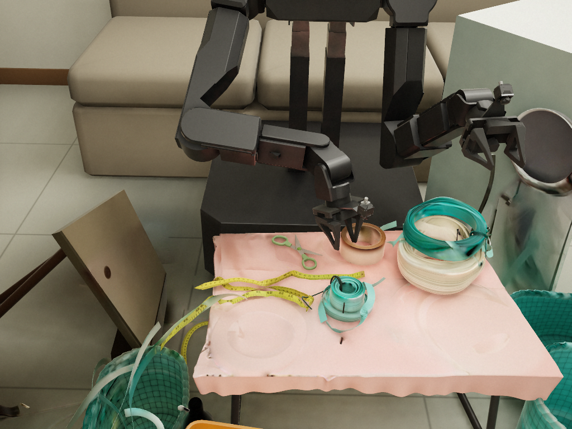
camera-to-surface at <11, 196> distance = 2.10 m
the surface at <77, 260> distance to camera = 1.23 m
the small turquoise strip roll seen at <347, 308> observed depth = 1.19 m
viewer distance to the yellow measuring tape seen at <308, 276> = 1.32 m
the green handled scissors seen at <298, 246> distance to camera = 1.40 m
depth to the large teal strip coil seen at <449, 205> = 1.36 m
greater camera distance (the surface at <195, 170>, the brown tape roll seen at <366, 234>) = The surface at <195, 170>
